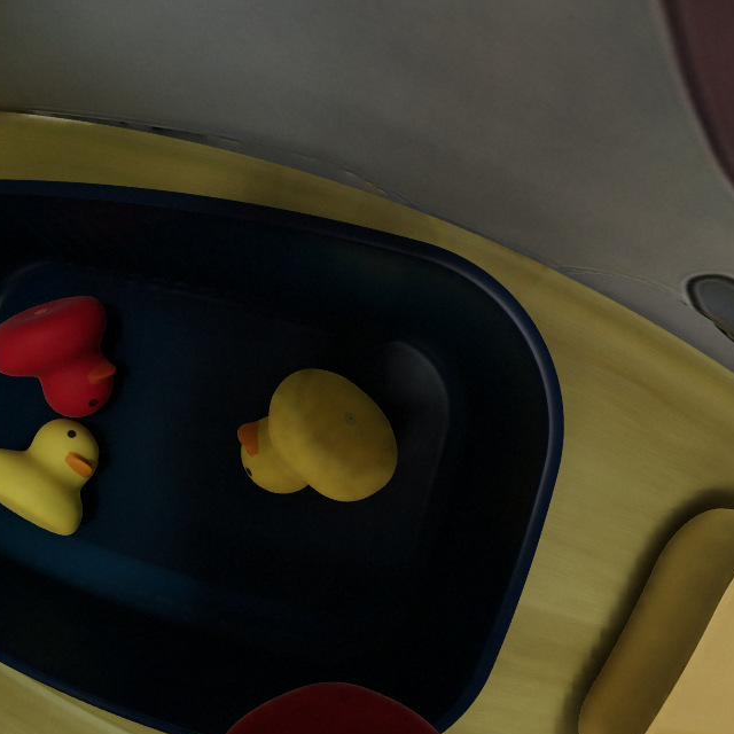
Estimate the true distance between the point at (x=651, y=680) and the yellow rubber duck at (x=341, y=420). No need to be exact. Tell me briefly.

It comes to 0.16 metres.

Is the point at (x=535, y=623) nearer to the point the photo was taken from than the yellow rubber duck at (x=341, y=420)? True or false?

false

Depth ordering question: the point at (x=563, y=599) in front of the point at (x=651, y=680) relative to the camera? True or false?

false

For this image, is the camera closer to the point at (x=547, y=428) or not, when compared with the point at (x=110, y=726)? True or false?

true

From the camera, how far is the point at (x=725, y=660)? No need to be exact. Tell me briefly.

0.18 metres or so.

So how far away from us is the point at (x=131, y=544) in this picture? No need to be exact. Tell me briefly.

Roughly 0.17 metres from the viewpoint.

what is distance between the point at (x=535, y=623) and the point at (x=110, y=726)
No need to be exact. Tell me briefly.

Just about 0.21 metres.

